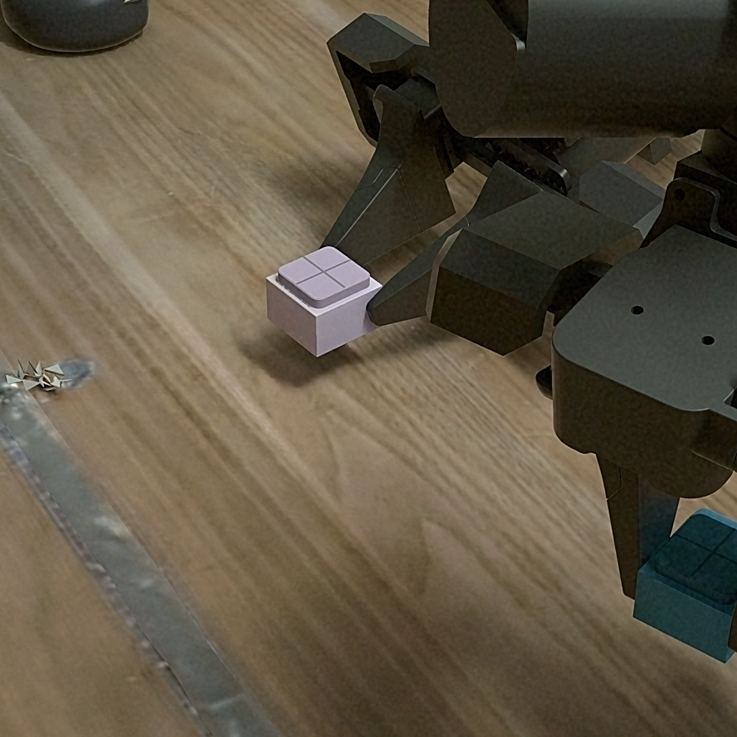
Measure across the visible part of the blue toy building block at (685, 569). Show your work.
True size ≈ 3.7 cm
Edge pixels: (683, 643), (687, 518)
Size in pixels = √((687 - 683)² + (643 - 518)²) = 125 px
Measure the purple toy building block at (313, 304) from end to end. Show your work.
True size ≈ 4.3 cm
Edge pixels: (274, 323), (371, 277)
Size in pixels = √((371 - 274)² + (323 - 277)²) = 107 px
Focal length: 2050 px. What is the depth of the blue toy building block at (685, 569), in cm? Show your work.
Depth = focal length × true size / size in pixels = 2050 × 3.7 / 125 = 60.7 cm
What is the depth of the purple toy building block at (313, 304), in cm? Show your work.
Depth = focal length × true size / size in pixels = 2050 × 4.3 / 107 = 82.4 cm
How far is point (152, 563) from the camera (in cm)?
70.4
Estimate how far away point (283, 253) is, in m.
0.854
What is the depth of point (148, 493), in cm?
73.3
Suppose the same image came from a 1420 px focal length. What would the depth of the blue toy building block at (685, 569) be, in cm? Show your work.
Depth = focal length × true size / size in pixels = 1420 × 3.7 / 125 = 42.0 cm
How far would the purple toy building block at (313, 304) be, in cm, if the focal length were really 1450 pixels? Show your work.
Depth = focal length × true size / size in pixels = 1450 × 4.3 / 107 = 58.3 cm
